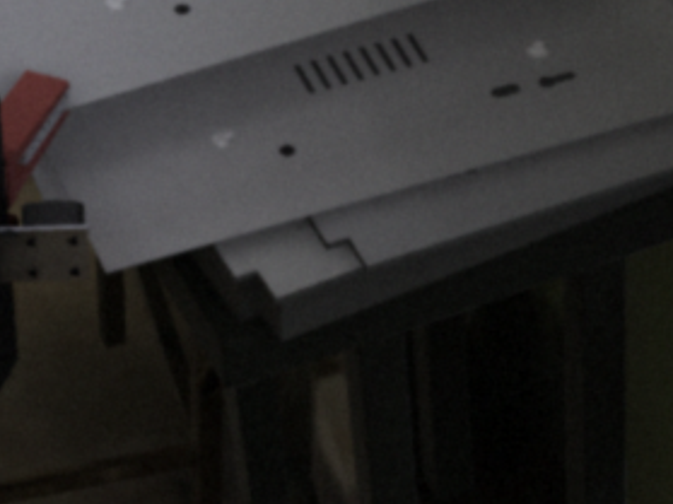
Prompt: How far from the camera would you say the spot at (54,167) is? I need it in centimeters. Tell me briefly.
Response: Close to 135 cm.

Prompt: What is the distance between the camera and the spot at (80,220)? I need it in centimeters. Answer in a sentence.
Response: I'd say 124 cm.

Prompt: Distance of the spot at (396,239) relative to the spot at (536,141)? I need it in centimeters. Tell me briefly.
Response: About 8 cm apart.

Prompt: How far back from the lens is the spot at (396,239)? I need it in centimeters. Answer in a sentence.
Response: Its depth is about 133 cm.

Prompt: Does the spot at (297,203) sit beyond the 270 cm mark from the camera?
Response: No.

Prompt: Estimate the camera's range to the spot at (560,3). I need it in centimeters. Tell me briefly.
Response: Somewhere near 143 cm.

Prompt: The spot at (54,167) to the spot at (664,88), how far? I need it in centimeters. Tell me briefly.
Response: Around 26 cm.

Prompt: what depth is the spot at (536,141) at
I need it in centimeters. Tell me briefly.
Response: Looks like 136 cm.

